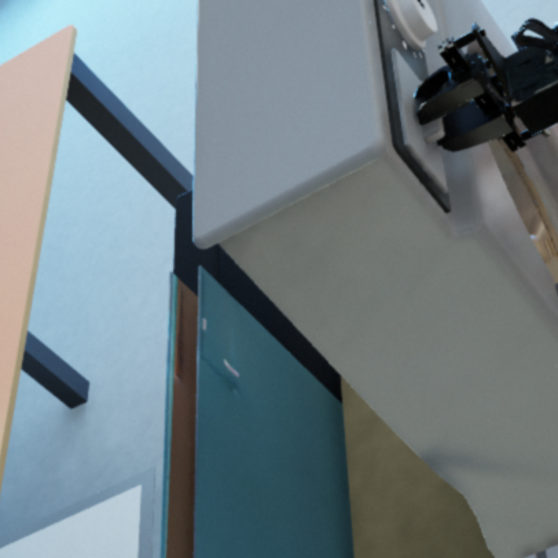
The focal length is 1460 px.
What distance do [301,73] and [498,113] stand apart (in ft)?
0.44

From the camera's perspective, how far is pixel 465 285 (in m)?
0.97

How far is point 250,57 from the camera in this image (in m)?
1.02

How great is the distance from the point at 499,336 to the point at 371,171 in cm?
17.8

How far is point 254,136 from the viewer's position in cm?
95.9

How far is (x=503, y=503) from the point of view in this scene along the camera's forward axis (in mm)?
1137

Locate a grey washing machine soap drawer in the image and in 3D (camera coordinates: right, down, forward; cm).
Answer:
(425, 155), at (9.3, -7.8, 92.6)

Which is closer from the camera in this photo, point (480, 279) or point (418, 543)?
point (480, 279)

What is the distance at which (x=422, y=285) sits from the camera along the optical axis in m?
0.97

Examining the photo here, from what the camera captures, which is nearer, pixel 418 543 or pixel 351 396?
pixel 418 543

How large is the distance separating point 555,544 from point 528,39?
462mm

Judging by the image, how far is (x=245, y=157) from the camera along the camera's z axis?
3.119ft

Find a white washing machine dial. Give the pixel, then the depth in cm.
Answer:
(418, 29), 102.5 cm

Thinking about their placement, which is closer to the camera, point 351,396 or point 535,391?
point 535,391

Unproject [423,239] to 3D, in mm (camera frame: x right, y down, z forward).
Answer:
(93, -25, 938)

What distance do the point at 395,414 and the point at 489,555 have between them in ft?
1.49

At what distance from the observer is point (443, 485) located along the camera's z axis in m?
1.55

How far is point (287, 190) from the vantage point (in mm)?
901

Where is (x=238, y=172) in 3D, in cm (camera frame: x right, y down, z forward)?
(-2.6, -6.9, 94.5)
